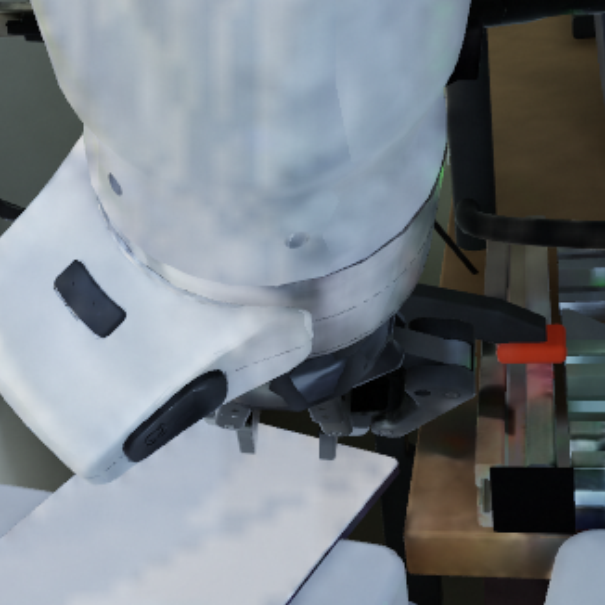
| sensor-to-spot at pixel [527, 179] distance | 90.8 centimetres. |
| the spot at pixel [535, 104] range from camera | 105.5 centimetres. |
| sensor-to-spot at pixel [468, 379] distance | 38.6 centimetres. |
| the spot at pixel [221, 433]–the spot at pixel [177, 409] distance | 34.8 centimetres. |
| the spot at pixel [221, 433] distance to camera | 61.9 centimetres. |
